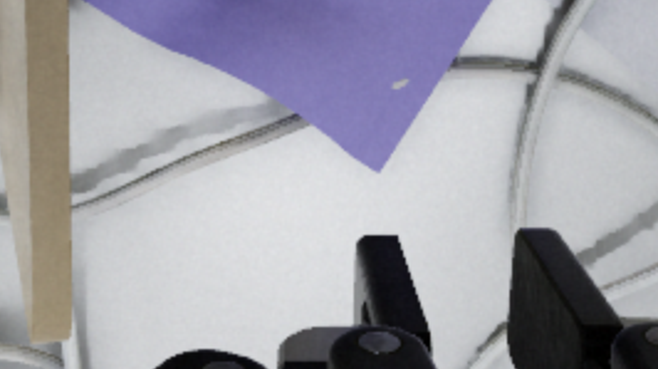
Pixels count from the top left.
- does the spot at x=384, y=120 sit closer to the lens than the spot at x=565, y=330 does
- Nope.
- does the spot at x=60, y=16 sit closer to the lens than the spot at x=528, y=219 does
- Yep.
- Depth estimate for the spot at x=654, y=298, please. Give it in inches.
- 21.0 in.
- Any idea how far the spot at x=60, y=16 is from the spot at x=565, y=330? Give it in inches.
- 5.5 in.
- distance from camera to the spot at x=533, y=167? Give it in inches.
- 20.1 in.
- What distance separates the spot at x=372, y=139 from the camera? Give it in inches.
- 19.3 in.
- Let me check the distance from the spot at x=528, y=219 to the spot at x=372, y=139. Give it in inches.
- 3.5 in.
